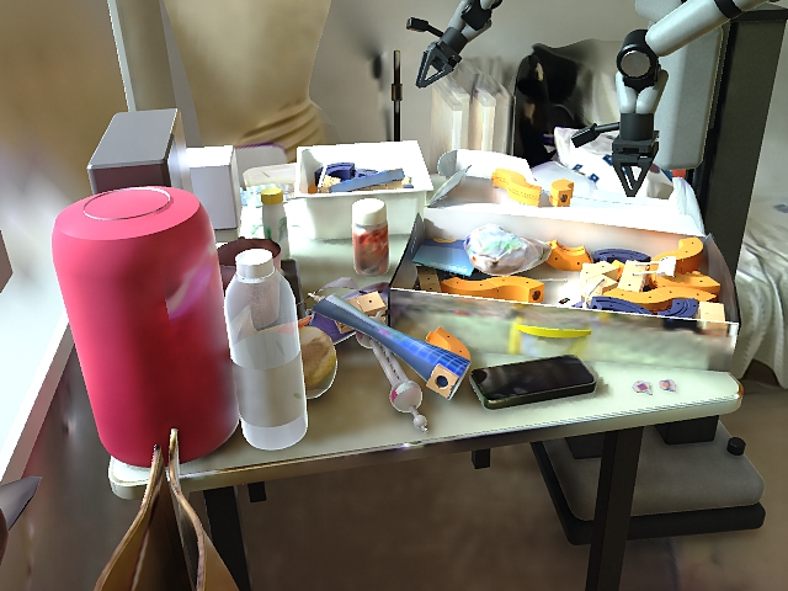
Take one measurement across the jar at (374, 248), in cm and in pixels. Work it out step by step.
True size ≈ 6.3 cm
Opposite edges: (353, 248), (388, 248)
Size in pixels = 388 - 353 = 35 px
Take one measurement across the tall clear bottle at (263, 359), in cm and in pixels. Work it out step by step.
True size ≈ 8.6 cm
Opposite edges: (231, 364), (301, 354)
Size in pixels = sqrt((301 - 231)^2 + (364 - 354)^2) = 71 px
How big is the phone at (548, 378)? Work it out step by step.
True size ≈ 16.9 cm
Opposite edges: (475, 391), (590, 372)
Size in pixels = sqrt((590 - 475)^2 + (391 - 372)^2) = 117 px
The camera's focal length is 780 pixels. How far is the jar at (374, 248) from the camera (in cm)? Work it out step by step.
Depth = focal length * true size / size in pixels = 780 * 6.3 / 35 = 140.4 cm
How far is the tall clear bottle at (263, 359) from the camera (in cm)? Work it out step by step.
Depth = focal length * true size / size in pixels = 780 * 8.6 / 71 = 94.5 cm
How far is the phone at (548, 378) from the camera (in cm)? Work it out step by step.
Depth = focal length * true size / size in pixels = 780 * 16.9 / 117 = 112.7 cm
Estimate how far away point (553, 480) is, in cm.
199.5
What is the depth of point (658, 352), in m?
1.14
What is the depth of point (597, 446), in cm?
195.6
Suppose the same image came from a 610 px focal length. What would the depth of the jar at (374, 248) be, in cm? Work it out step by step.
Depth = focal length * true size / size in pixels = 610 * 6.3 / 35 = 109.8 cm
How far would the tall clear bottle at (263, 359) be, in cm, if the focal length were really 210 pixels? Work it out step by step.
Depth = focal length * true size / size in pixels = 210 * 8.6 / 71 = 25.4 cm
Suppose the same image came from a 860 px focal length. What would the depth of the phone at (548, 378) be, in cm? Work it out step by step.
Depth = focal length * true size / size in pixels = 860 * 16.9 / 117 = 124.2 cm
